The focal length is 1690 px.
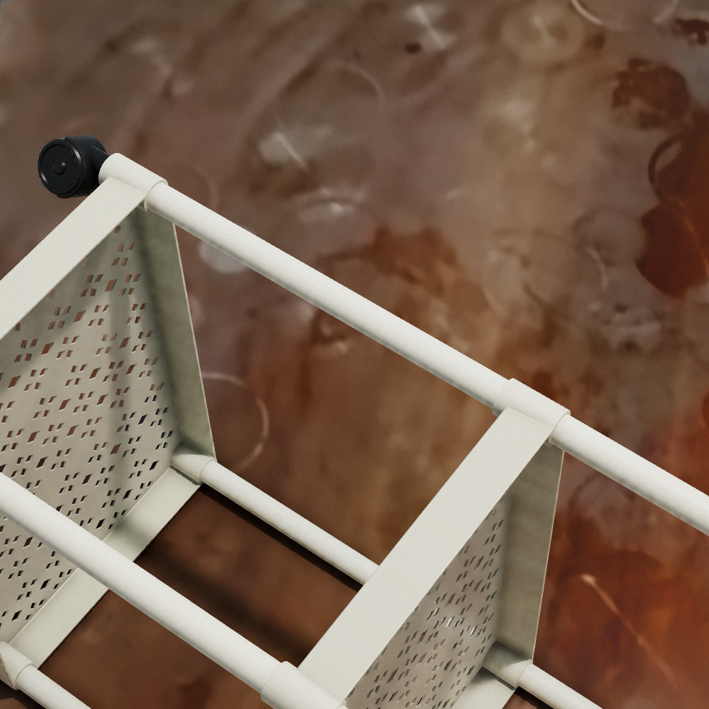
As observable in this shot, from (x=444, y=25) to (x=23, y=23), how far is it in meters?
0.342

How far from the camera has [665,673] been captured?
3.407ft

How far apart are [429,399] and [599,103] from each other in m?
0.303

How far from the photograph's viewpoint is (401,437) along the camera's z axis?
114.1 cm

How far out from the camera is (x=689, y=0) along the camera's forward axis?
1370 millimetres

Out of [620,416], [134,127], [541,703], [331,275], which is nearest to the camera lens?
[541,703]

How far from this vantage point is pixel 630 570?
1.079m

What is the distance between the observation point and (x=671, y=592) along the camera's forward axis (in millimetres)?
1069

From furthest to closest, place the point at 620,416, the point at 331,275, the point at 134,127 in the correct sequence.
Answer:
the point at 134,127, the point at 331,275, the point at 620,416

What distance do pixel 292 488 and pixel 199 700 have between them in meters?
0.158

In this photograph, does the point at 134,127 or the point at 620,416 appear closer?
the point at 620,416

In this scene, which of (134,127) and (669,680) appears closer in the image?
(669,680)

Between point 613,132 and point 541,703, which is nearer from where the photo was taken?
point 541,703

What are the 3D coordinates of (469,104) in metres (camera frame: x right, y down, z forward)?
(0.089, -0.194, 1.313)

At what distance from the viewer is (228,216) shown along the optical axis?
125.7 cm

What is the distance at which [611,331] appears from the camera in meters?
1.186

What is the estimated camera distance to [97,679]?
3.439 feet

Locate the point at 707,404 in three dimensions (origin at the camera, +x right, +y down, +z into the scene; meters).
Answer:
(0.239, 0.034, 1.148)

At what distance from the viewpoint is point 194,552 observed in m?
1.097

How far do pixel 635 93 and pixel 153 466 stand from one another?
482 mm

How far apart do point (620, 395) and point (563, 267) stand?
0.376ft

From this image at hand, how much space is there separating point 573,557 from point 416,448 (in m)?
0.130

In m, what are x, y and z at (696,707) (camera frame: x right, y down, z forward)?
(0.207, 0.213, 1.025)
